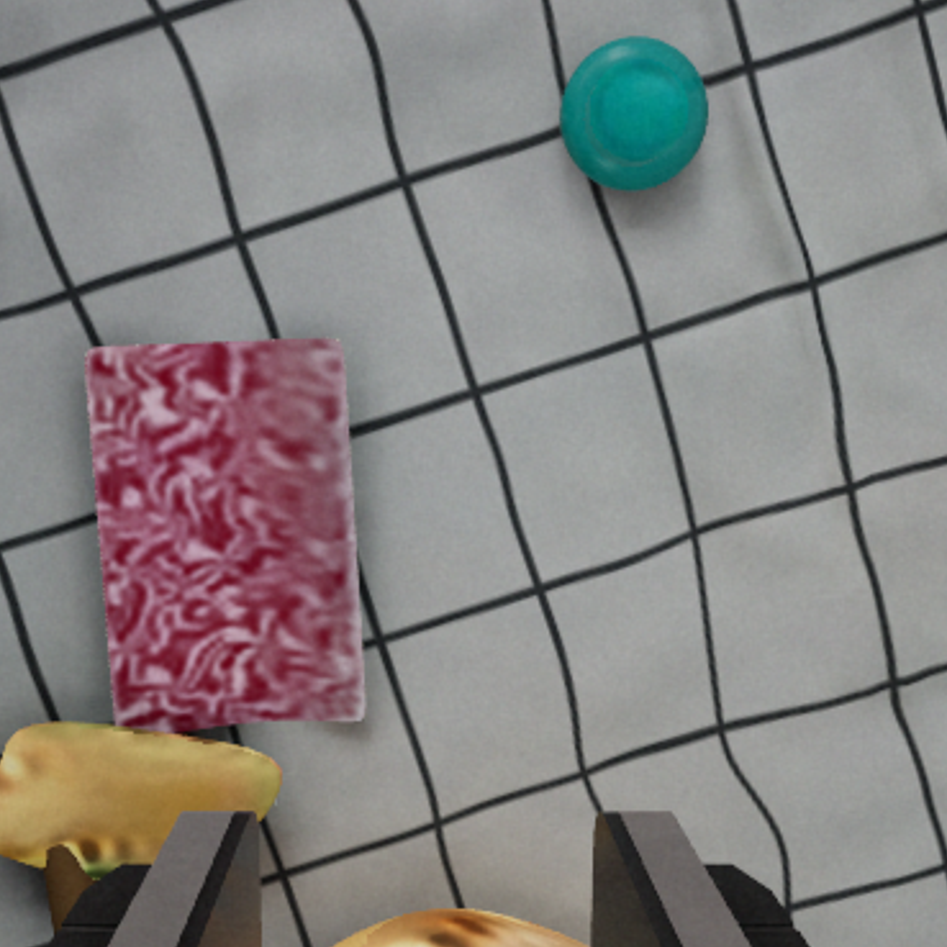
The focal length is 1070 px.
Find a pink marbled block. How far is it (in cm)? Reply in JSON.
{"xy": [178, 473], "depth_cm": 23.5}
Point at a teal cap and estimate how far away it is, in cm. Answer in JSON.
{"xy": [640, 129], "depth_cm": 21.9}
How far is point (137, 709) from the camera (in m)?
0.237
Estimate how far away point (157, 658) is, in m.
0.237
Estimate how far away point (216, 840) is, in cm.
9.5
